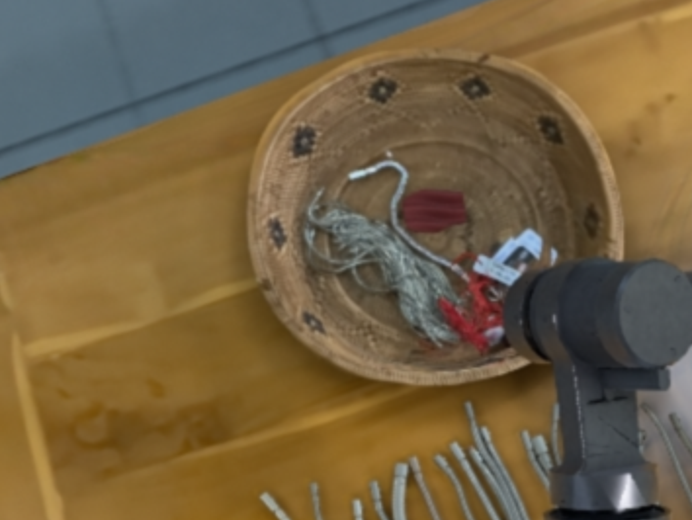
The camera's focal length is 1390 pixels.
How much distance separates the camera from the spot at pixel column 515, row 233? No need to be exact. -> Its depth is about 45 inches.
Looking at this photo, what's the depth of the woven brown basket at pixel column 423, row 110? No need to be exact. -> Approximately 46 inches.
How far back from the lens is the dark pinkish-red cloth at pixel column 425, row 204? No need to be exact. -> The depth is 45 inches.
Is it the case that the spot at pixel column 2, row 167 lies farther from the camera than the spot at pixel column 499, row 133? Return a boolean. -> true
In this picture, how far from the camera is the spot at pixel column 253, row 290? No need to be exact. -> 45 inches from the camera.
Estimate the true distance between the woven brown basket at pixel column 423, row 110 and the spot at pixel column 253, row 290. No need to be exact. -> 8 inches or so.
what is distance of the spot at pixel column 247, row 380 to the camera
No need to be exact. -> About 44 inches.
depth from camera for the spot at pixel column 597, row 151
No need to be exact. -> It's 44 inches away.
